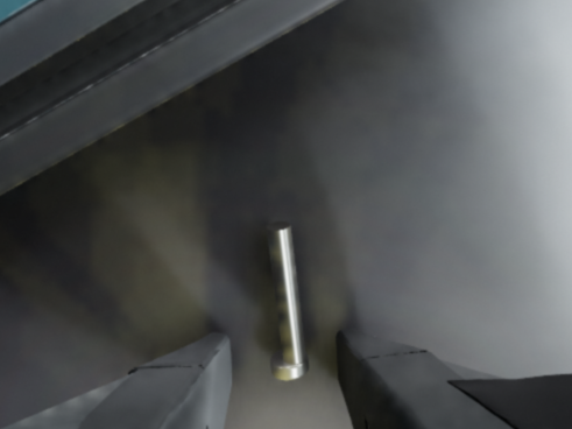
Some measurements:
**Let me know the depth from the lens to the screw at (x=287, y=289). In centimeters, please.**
Looks like 15.4 centimeters.

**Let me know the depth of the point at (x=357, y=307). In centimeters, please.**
Looks like 16.2 centimeters.

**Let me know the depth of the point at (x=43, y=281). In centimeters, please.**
Looks like 16.0 centimeters.

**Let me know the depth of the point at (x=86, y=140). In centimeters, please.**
Looks like 12.8 centimeters.

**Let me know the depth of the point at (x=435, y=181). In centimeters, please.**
Looks like 15.1 centimeters.

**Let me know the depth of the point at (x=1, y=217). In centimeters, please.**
Looks like 15.5 centimeters.

